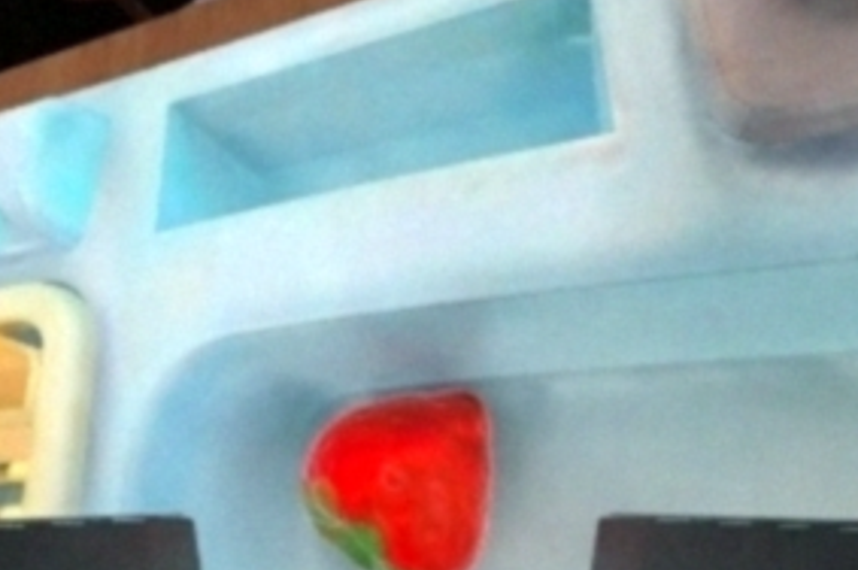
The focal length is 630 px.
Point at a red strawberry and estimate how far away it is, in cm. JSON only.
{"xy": [371, 462], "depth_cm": 11.8}
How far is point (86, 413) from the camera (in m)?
0.121
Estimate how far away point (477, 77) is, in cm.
14.0
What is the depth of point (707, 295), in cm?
10.1
